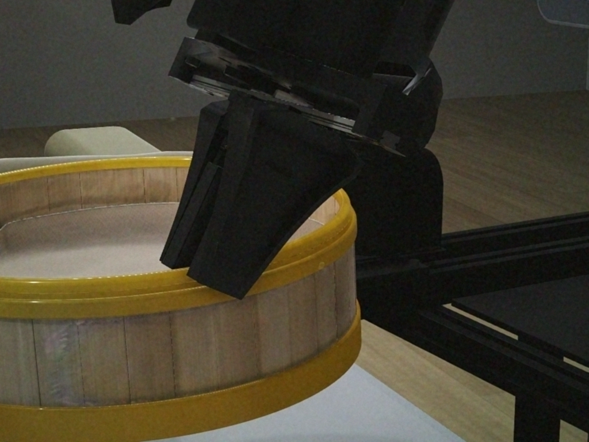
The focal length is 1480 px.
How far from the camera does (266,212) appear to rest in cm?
54.8

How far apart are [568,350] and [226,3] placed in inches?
26.13

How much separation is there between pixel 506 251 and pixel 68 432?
797 millimetres

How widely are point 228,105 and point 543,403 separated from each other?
60.2 cm

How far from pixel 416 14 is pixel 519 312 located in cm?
26.7

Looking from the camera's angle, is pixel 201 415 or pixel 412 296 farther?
pixel 412 296

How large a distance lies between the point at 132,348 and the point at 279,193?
0.08 metres

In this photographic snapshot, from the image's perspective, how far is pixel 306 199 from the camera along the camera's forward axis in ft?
1.81

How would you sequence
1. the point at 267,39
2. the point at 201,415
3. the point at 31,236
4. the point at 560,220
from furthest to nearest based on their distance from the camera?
the point at 560,220 > the point at 31,236 > the point at 201,415 > the point at 267,39

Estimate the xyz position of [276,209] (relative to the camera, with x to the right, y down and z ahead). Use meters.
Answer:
(-0.007, -0.004, 0.550)

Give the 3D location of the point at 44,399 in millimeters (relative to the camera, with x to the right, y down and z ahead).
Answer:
(-95, 68, 564)

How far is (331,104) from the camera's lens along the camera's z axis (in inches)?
20.73

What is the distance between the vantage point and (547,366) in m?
1.13

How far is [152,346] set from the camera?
0.56 m

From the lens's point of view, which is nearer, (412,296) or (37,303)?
(37,303)

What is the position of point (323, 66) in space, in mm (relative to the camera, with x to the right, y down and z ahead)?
(10, -54, 513)

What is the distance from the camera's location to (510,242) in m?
1.38

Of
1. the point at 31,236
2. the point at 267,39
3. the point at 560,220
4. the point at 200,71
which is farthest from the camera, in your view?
the point at 560,220

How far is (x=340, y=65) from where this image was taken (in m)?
0.54

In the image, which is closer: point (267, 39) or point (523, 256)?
point (267, 39)

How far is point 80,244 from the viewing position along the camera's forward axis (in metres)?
0.74

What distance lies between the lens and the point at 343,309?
2.048 ft

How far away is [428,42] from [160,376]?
2.469ft
